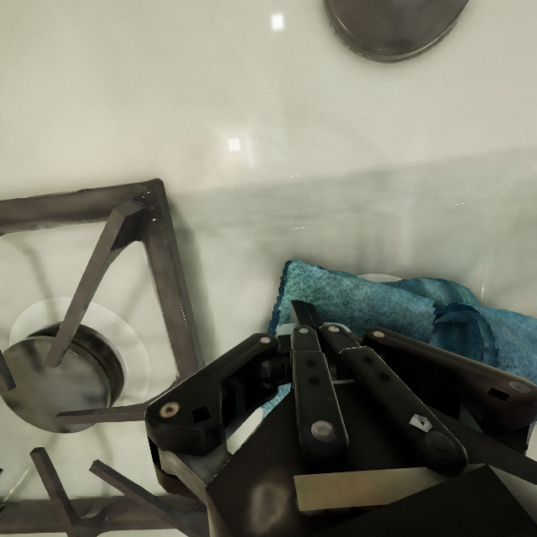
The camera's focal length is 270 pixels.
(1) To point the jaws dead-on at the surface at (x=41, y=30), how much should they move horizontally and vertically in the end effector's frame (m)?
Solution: The in-plane displacement from the gripper axis to the surface at (x=41, y=30) amounts to 0.13 m to the left and 0.15 m up.
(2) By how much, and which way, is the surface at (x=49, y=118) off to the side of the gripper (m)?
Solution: Measured left/right from the fingertips, the surface at (x=49, y=118) sits 0.14 m to the left.
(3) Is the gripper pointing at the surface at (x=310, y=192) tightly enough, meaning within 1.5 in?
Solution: no
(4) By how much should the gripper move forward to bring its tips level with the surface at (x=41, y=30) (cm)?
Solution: For the fingertips to be even with the surface at (x=41, y=30), the arm must advance 1 cm.
